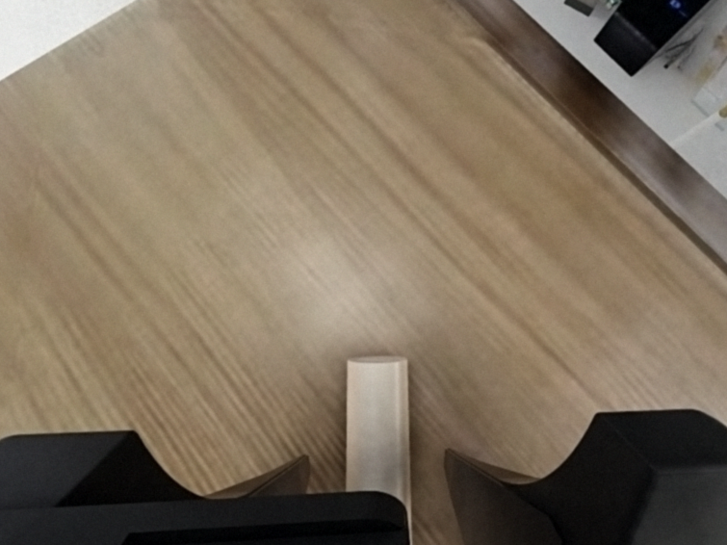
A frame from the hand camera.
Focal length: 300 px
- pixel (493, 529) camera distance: 8 centimeters
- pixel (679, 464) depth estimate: 4 centimeters
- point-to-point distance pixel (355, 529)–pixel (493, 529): 8 centimeters
